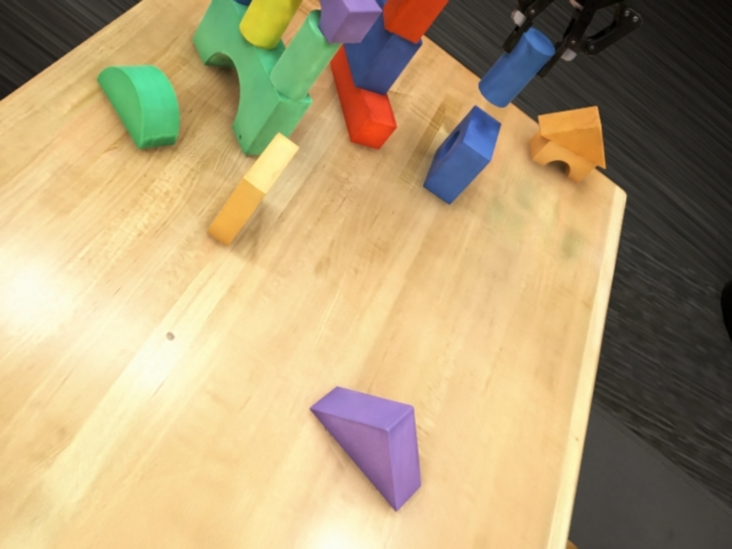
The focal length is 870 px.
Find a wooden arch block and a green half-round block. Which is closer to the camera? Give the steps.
Wooden arch block: at (579, 167), depth ≈ 109.7 cm
Green half-round block: at (156, 111), depth ≈ 74.0 cm
Compare the depths: 74.0 < 109.7
Closer: green half-round block
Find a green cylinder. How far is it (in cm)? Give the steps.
Location: (311, 56)
Edge pixels: (289, 43), (324, 68)
Apparent size = √((324 − 289)² + (68 − 43)²) = 43 px
Actual size ≈ 3.7 cm
Depth = focal length × actual size / apparent size = 870 × 3.7 / 43 = 74.9 cm
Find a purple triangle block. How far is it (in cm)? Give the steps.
Location: (343, 414)
Edge pixels: (344, 388), (421, 478)
Apparent size = √((421 − 344)² + (478 − 388)²) = 118 px
Actual size ≈ 9.4 cm
Depth = focal length × actual size / apparent size = 870 × 9.4 / 118 = 69.3 cm
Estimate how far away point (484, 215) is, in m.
0.966
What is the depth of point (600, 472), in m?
2.316
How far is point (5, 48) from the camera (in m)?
2.067
